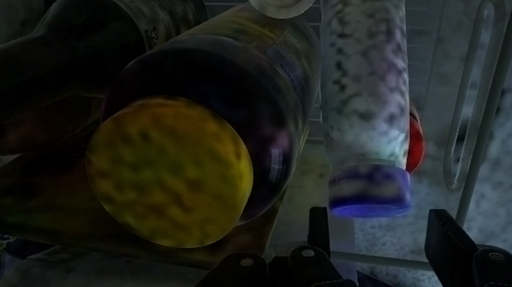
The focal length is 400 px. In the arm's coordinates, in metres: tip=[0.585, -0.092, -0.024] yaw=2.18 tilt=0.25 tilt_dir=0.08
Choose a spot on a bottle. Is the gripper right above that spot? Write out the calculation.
Bottle: at (357, 136)
Spot straight below the gripper: (373, 211)
Error right in the image: about -0.010 m
Error up in the image: about 0.036 m
Image right, in the arm's axes = (cos(yaw), sin(yaw)) = (cos(2.18), sin(2.18)) = (-0.572, 0.820)
Image up, in the arm's axes = (-sin(yaw), cos(yaw)) = (-0.820, -0.572)
Move = error right * image right + error up * image up = -0.010 * (-0.572, 0.820) + 0.036 * (-0.820, -0.572) = (-0.024, -0.029) m
Target = tip + move = (0.585, -0.092) + (-0.024, -0.029) = (0.561, -0.121) m
Length of the move = sqrt((-0.024)^2 + (-0.029)^2) = 0.038 m
Lined up (within 0.02 m)? 0.038 >= 0.02, so no
